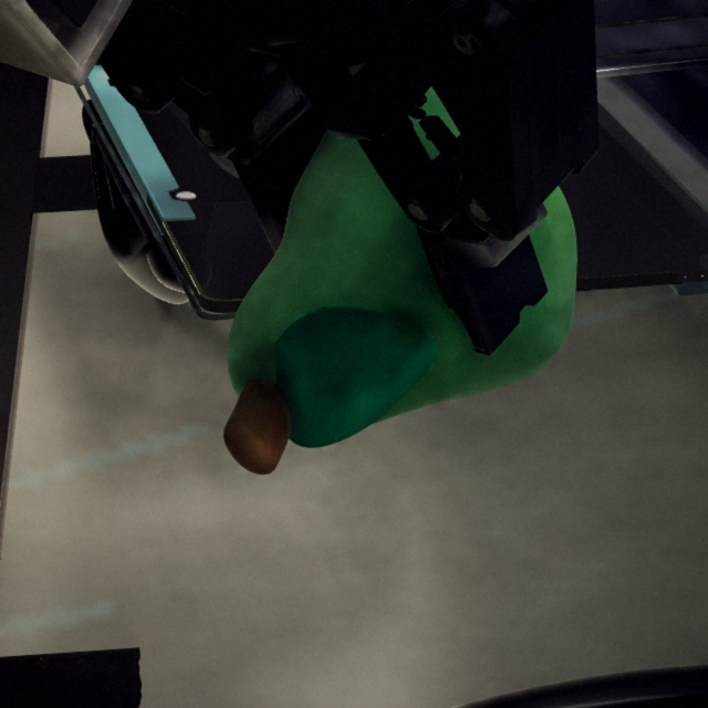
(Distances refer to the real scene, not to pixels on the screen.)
Q: Between point x=117, y=21 and point x=278, y=512, what's the distance?
A: Approximately 0.275m.
Q: Which is farther out, point x=387, y=24 or point x=472, y=537?
A: Point x=472, y=537.
Q: Point x=278, y=512 — depth?
A: Approximately 0.665m.
Q: Give me the range from the camera to point x=263, y=410.
A: Approximately 0.553m.
